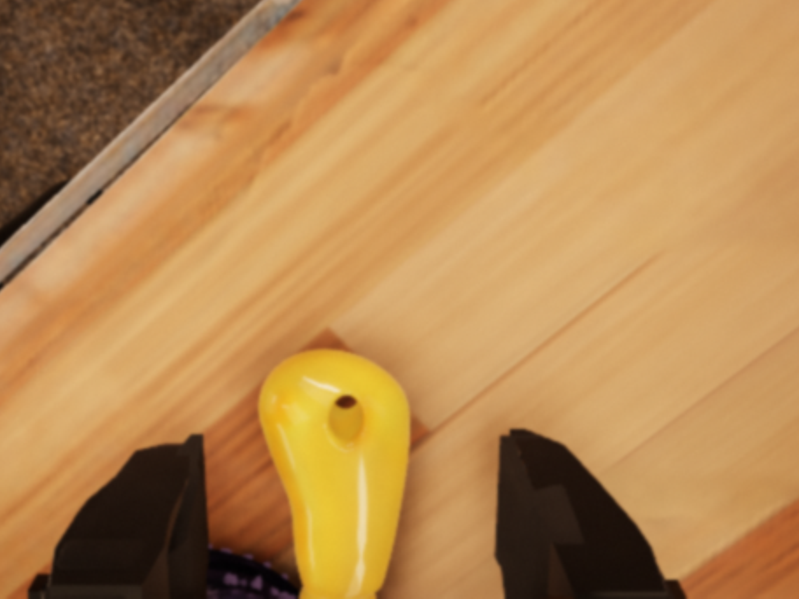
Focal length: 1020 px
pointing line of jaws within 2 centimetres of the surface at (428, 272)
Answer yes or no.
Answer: no
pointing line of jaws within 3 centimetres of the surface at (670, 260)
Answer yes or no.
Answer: no
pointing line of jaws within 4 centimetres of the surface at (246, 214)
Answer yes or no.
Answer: no
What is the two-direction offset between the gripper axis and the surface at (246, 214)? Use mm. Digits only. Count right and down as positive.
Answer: (-20, -46)
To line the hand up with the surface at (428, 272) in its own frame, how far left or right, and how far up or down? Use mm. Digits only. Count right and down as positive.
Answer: (14, -35)
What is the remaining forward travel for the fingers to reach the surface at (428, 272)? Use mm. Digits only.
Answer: 18
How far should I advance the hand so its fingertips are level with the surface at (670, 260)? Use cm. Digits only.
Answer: 1.8
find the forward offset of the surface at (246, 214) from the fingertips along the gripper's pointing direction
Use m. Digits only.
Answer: 0.018
